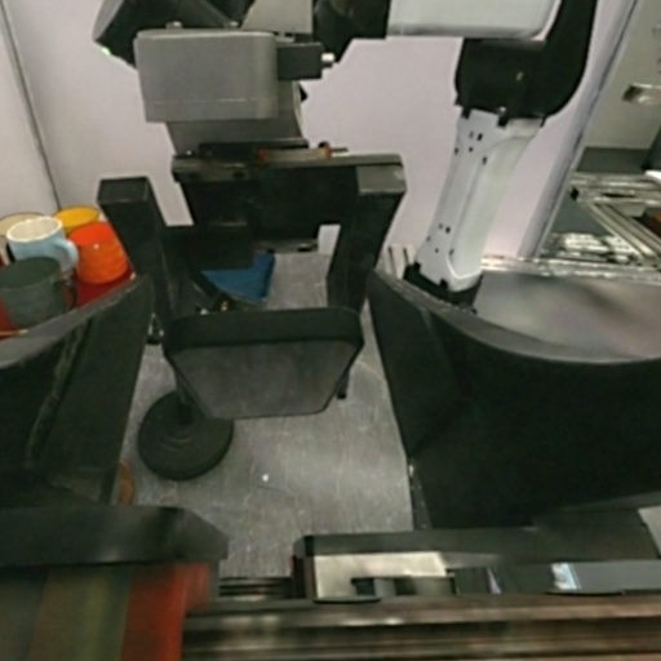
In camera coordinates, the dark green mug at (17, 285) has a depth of 55 cm.
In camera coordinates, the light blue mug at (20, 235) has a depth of 57 cm.
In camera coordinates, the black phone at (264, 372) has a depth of 18 cm.
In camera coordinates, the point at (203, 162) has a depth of 15 cm.
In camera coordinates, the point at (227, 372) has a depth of 17 cm.
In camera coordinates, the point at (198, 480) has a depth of 45 cm.
